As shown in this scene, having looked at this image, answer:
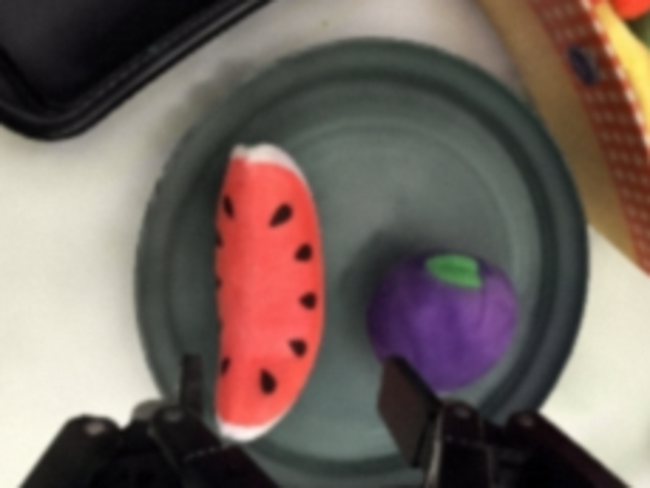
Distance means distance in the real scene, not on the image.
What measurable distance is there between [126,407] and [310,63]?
0.213m

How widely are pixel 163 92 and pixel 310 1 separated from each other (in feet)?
0.306

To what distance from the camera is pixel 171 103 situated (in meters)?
0.250

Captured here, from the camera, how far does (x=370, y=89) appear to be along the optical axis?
0.264m

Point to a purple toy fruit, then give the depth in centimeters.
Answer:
(481, 307), 23.0 centimeters

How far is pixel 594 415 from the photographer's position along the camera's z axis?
0.343 m

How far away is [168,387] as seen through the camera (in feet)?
0.785

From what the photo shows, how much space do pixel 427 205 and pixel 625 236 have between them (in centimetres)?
11.9

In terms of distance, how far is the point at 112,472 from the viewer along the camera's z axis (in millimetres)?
98

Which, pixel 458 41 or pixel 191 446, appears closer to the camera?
pixel 191 446

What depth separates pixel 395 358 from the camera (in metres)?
0.164

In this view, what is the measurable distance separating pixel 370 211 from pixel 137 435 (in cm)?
19.0

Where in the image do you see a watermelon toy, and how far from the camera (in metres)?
[251, 234], 0.219 metres

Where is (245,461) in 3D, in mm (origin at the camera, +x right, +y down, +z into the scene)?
(-14, 41, 90)

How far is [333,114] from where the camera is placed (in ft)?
0.861

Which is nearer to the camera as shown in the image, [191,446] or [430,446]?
[191,446]

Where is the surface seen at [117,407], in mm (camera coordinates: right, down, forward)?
(-118, 94, 266)

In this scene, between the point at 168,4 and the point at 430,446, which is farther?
the point at 168,4

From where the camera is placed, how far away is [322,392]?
284 millimetres
